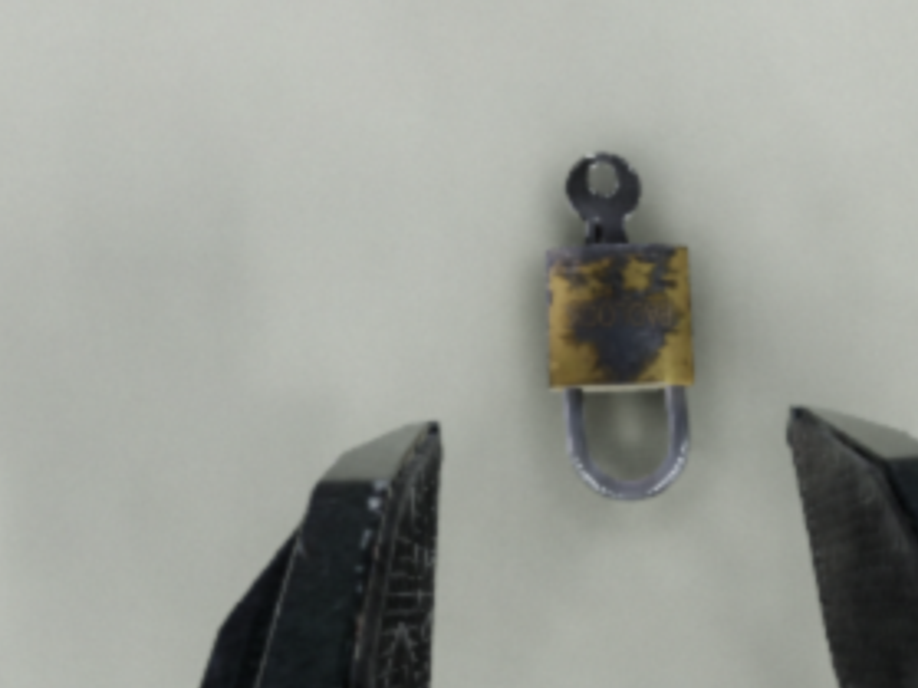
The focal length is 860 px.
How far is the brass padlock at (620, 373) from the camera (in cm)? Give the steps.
Real span: about 5.9 cm
Edges: (620, 158), (620, 500)
Span in the image = 500 - 158 = 342 px
Depth = focal length * real span / span in the image = 860 * 5.9 / 342 = 14.8 cm
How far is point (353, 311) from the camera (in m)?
0.154
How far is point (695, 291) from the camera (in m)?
0.154
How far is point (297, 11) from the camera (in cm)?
15.8
